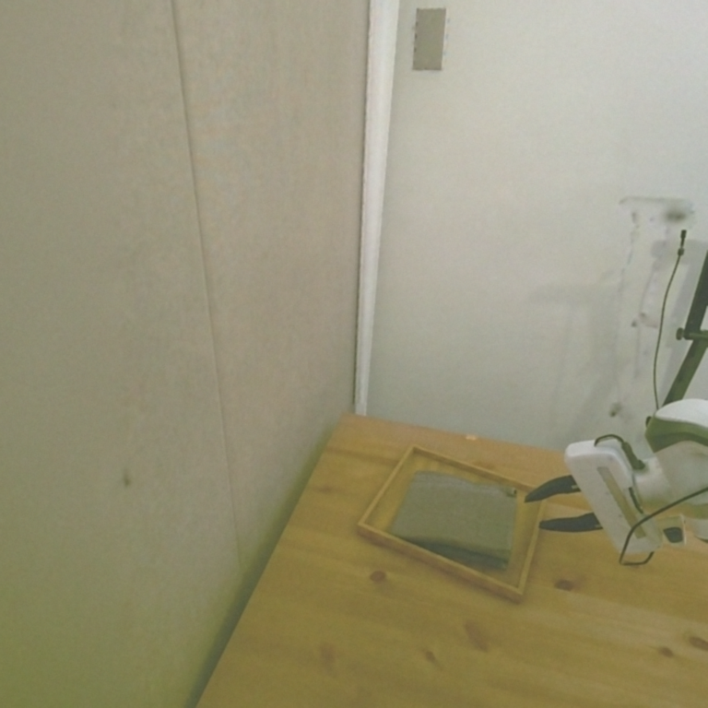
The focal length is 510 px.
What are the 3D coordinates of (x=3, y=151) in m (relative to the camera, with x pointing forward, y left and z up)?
(0.316, 0.217, 0.125)

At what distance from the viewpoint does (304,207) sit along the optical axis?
89.2 cm

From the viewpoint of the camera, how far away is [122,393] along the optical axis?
1.548ft

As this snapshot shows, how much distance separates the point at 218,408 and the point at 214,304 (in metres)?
0.149

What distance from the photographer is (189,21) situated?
20.17 inches

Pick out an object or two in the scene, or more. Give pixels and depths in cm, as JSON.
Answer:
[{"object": "wooden tray wall", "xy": [385, 486], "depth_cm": 99.9}, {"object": "towel", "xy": [469, 528], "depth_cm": 86.3}]

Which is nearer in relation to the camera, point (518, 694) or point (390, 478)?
point (518, 694)

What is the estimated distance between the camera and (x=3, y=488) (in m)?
0.346

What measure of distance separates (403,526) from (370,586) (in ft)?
0.385

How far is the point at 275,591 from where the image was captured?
2.690ft

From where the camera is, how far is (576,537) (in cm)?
93.4

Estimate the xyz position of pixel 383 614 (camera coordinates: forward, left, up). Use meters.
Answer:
(0.791, -0.045, -0.402)

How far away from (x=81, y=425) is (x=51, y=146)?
8.39 inches

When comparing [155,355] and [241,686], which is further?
[241,686]

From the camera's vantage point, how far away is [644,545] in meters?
0.787

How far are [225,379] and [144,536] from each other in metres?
0.237

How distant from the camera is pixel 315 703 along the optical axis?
2.221 feet

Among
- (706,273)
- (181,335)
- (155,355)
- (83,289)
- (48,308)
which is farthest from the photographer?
(706,273)
